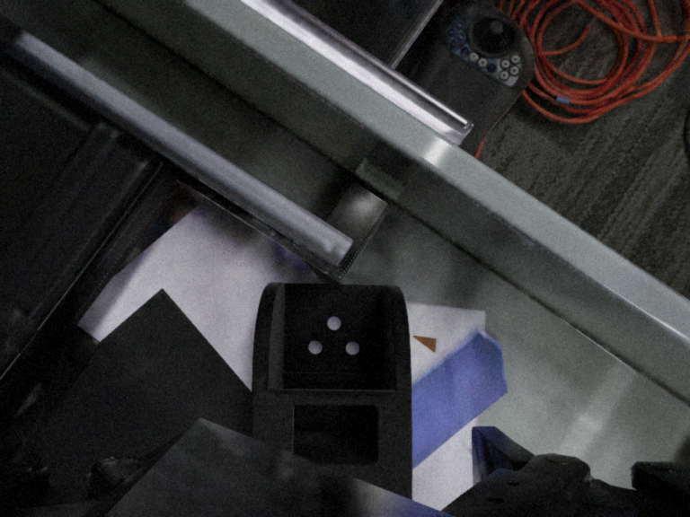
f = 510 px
In the camera picture, the vertical way to aim at pixel column 270, row 144 is up.
In the camera picture, the vertical way to aim at pixel column 223, row 98 is up.
In the camera picture, the vertical way to aim at pixel column 29, row 17 is up.
Projected onto the approach axis, the distance from the fingertips to pixel column 29, row 17 comes to 0.9 inches.
Counting only the direction the gripper points, pixel column 270, row 144 is ahead of the jaw tips by 1.0 inches.
